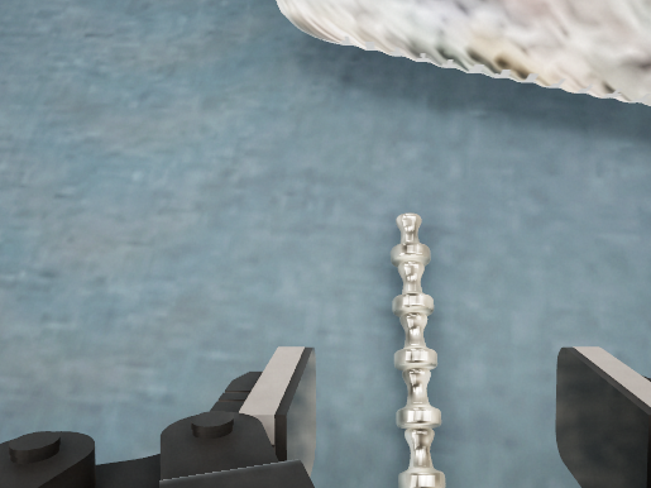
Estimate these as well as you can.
Prompt: From the camera's point of view, is the point at (569, 401) or the point at (410, 285) farther away? Answer in a sentence.
Response: The point at (410, 285) is further.

Prompt: Say which is nearer to the lens: the small segmented metal bar seen at (416, 258) or the point at (585, 410). Answer in a sentence.
Response: The point at (585, 410) is closest.

Prompt: How far are the point at (590, 89) and the small segmented metal bar seen at (416, 258) from each other? Answer in a sentence.
Response: The distance is about 8.0 cm.

Prompt: Tell me whether the point at (564, 0) is closer to the camera than the point at (563, 376).
Response: No

Prompt: please estimate depth for the point at (534, 20)
Answer in a sentence.
Response: It's about 16.8 cm away.

Prompt: the depth at the point at (590, 89)? Tell me briefly.
Response: 18.7 cm, roughly.

Prompt: I'd like to know the distance between the point at (534, 20) and the point at (569, 401). Tell me briefly.
Response: Estimated: 11.2 cm.

